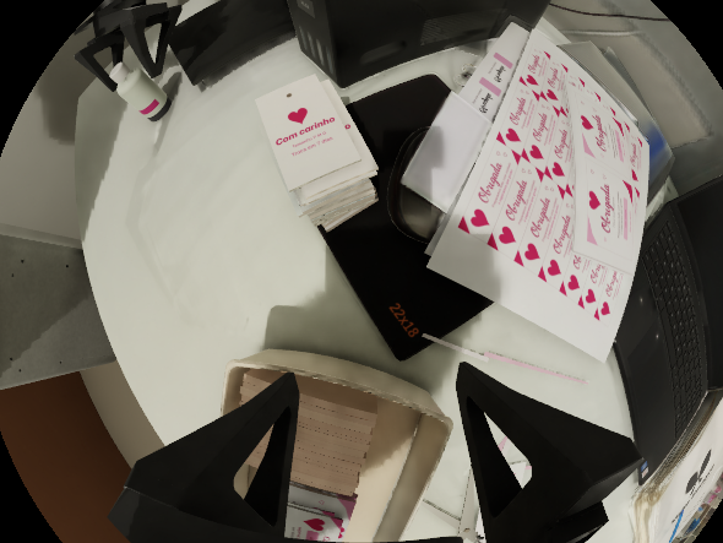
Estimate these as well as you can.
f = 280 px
How do I reposition the tool tip sideways and up or down so it's aimed at the pink printed sheets seen at (596, 180)?
20.9 cm to the right, then 9.6 cm up
How do I reposition the tool tip sideways and up or down so it's aimed at the surface at (521, 164)?
11.8 cm to the right, then 9.4 cm up
How do I reposition the tool tip sideways and up or down so it's aimed at the surface at (347, 179)?
1.5 cm to the left, then 7.5 cm up
